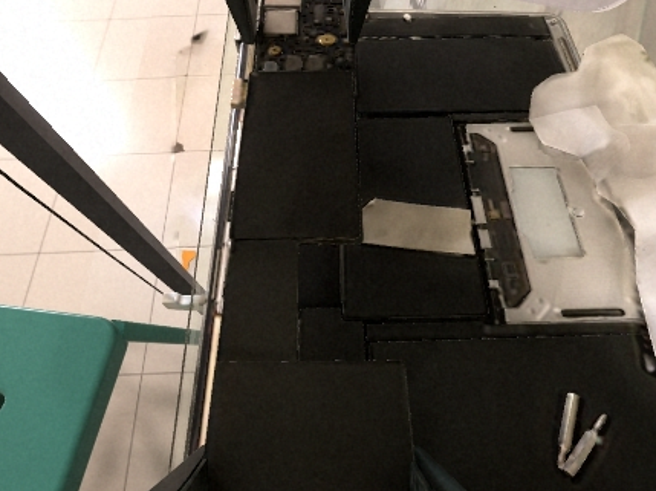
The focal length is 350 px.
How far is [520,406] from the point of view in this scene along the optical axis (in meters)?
0.132

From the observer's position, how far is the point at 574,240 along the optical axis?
0.561 feet

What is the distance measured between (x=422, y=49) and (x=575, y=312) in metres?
0.176

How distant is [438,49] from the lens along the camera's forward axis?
230mm

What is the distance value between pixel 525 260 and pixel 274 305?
12.9 cm

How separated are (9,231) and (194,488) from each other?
154.5cm

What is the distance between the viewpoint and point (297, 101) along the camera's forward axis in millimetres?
126

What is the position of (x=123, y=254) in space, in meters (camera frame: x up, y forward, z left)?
(-0.039, 1.146, 0.673)

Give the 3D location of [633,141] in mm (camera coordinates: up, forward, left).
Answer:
(49, 178, -150)

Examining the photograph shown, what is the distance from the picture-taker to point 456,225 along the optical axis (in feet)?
0.551

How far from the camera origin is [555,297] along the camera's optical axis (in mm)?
156

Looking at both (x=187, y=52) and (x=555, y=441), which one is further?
(x=187, y=52)

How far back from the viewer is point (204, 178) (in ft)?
4.234

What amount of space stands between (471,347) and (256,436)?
10.1 centimetres

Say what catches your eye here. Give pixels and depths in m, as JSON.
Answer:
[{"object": "beige strip", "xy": [419, 227], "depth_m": 0.168}]

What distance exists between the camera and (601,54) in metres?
0.219

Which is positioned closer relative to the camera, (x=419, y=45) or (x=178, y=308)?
(x=178, y=308)

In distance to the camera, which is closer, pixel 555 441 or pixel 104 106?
pixel 555 441
